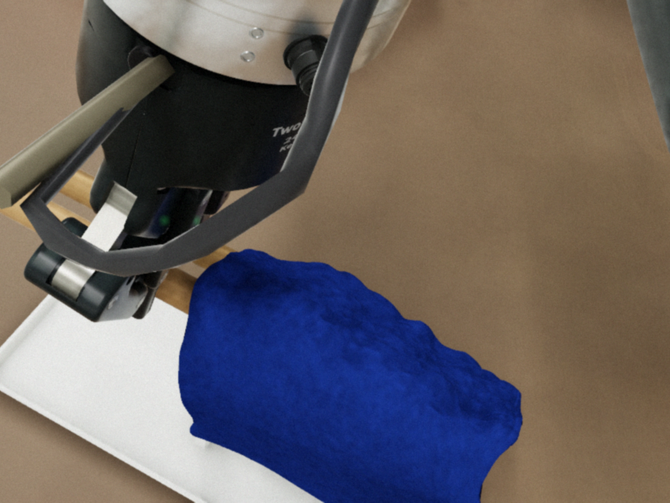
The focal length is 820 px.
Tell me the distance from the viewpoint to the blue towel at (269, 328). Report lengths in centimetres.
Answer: Roughly 32.2 cm
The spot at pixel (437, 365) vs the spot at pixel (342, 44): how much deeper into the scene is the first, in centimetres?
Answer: Roughly 24.1 cm
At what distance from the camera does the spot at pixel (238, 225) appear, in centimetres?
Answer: Roughly 11.7 cm
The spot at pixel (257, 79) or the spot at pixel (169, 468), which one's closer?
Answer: The spot at pixel (257, 79)
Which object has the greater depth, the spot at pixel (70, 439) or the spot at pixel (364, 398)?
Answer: The spot at pixel (70, 439)
